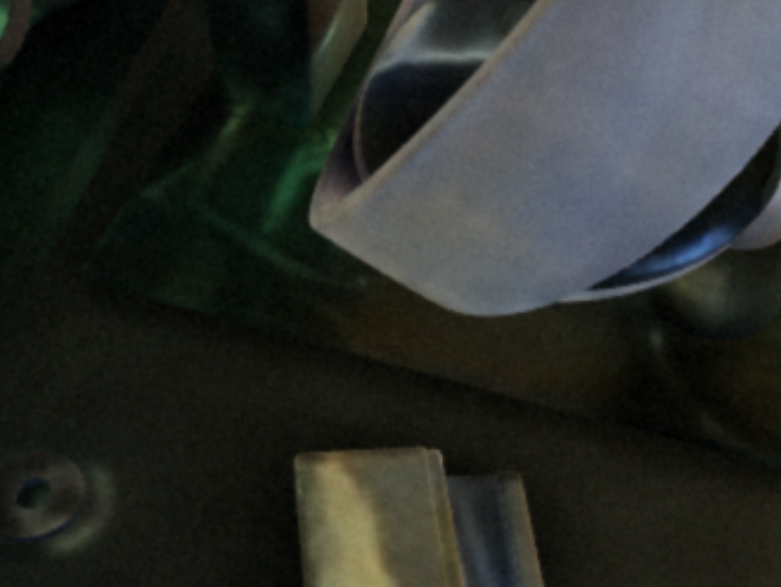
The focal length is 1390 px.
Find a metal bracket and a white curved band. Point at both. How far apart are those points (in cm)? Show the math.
Metal bracket: pixel (412, 552), depth ≈ 24.4 cm
White curved band: pixel (559, 143), depth ≈ 16.7 cm
Difference across the image ≈ 7.1 cm
Depth difference = 24.4 - 16.7 = 7.7 cm
Distance = √(difference across the image² + depth difference²) = √(7.1² + 7.7²) = 10.5 cm
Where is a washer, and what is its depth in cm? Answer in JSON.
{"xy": [27, 526], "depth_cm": 25.8}
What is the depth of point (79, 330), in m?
0.295
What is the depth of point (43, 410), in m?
0.280
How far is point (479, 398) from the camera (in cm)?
28.5
